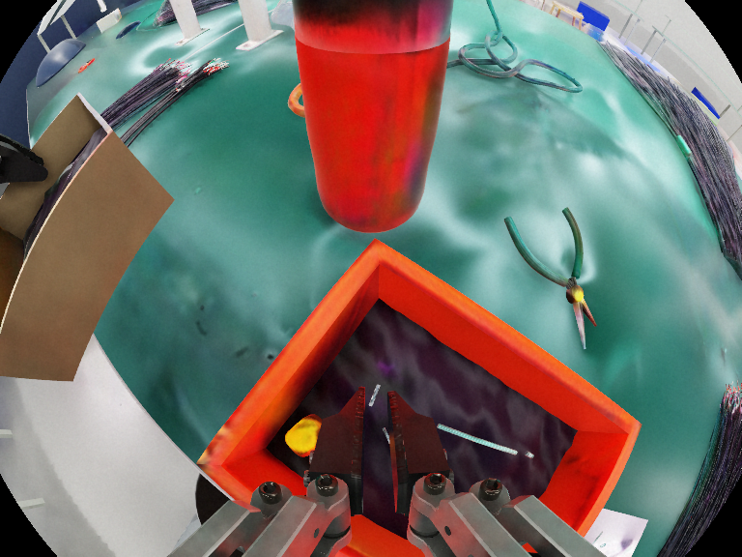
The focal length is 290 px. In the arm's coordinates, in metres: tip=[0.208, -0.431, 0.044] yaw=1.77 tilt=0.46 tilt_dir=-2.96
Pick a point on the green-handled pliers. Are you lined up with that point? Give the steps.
Green-handled pliers: pixel (576, 293)
Spot straight below the gripper: (375, 391)
Offset right in the picture ≈ 0.143 m
Offset up in the picture ≈ 0.054 m
Picture right, in the arm's axes = (cos(yaw), sin(yaw)) = (cos(1.77), sin(1.77)) = (-0.198, 0.980)
Picture up, in the arm's axes = (-sin(yaw), cos(yaw)) = (-0.980, -0.198)
Move = offset right × picture right + offset up × picture up = 0.143 × (-0.198, 0.980) + 0.054 × (-0.980, -0.198) = (-0.081, 0.129) m
Target = tip + move = (0.208, -0.431) + (-0.081, 0.129) = (0.127, -0.302) m
Distance to move = √((-0.081)² + 0.129²) = 0.152 m
Lined up (within 0.02 m)? 0.152 ≥ 0.02, so no
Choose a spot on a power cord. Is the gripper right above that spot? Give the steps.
Power cord: pixel (471, 65)
Spot straight below the gripper: (375, 391)
Offset right in the picture ≈ 0.114 m
Offset up in the picture ≈ 0.321 m
Picture right, in the arm's axes = (cos(yaw), sin(yaw)) = (cos(1.77), sin(1.77)) = (-0.198, 0.980)
Picture up, in the arm's axes = (-sin(yaw), cos(yaw)) = (-0.980, -0.198)
Move = offset right × picture right + offset up × picture up = 0.114 × (-0.198, 0.980) + 0.321 × (-0.980, -0.198) = (-0.337, 0.048) m
Target = tip + move = (0.208, -0.431) + (-0.337, 0.048) = (-0.129, -0.383) m
Distance to move = √((-0.337)² + 0.048²) = 0.340 m
Lined up (within 0.02 m)? 0.340 ≥ 0.02, so no
